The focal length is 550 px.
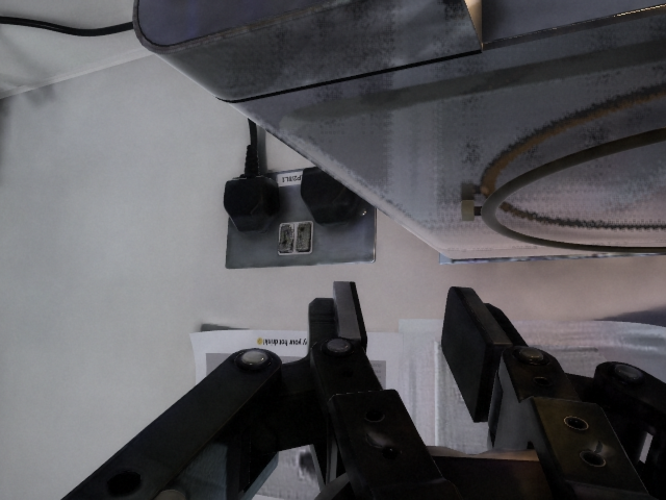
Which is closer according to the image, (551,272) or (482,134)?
(482,134)

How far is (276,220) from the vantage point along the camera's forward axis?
48.2 cm

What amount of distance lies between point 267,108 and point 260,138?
1.207ft

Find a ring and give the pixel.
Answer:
(469, 215)

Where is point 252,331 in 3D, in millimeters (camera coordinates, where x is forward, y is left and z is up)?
(474, 70, -71)

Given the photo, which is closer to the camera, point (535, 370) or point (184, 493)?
point (184, 493)

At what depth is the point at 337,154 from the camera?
0.180 metres

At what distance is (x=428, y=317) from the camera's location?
41.1 cm

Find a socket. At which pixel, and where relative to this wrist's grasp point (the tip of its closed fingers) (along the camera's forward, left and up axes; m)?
(343, 241), offset (0.282, 0.011, 0.026)

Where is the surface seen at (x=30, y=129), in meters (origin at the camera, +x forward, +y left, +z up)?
(0.672, 0.379, 0.151)

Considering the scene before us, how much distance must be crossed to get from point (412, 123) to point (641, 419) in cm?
9.0

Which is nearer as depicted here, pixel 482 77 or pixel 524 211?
pixel 482 77

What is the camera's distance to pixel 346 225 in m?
0.451

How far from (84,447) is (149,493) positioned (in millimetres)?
534

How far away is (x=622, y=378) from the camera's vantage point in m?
0.116

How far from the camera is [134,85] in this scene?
60.1 cm

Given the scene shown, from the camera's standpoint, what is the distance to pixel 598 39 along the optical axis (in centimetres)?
11.6

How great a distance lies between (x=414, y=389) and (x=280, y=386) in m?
0.308

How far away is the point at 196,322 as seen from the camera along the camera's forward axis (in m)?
0.505
